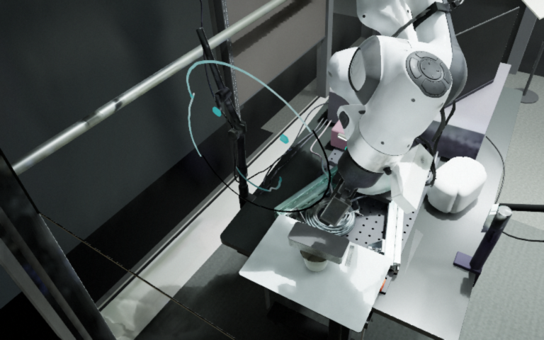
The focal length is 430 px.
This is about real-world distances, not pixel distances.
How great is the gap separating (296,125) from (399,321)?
1.896m

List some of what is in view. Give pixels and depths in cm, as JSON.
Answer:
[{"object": "white board", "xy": [350, 308], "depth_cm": 91.8}, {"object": "grey rectangular block", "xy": [333, 244], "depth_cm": 92.5}, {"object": "white rounded container", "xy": [456, 175], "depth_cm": 112.5}]

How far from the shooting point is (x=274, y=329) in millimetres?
1729

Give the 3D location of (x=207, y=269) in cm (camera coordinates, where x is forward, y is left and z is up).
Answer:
(196.1, 29.2, -45.3)

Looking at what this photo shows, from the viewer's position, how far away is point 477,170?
3.722 ft

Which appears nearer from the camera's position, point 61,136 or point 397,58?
point 397,58

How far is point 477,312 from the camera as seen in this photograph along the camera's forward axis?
173.9 centimetres

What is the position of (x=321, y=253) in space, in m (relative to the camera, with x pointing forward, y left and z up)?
(0.925, -0.106, -0.179)

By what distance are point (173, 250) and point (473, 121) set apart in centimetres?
142.6

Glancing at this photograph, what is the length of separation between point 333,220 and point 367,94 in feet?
0.744

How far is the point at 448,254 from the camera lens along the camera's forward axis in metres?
1.067

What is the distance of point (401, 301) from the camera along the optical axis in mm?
982

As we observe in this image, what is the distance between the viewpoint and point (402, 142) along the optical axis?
2.047 ft

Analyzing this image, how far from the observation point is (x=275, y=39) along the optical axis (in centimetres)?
220.8

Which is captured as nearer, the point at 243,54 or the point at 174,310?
the point at 174,310

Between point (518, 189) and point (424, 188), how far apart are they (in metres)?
1.319

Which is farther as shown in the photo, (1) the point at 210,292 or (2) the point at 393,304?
(1) the point at 210,292

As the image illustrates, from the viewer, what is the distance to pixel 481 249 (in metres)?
0.972
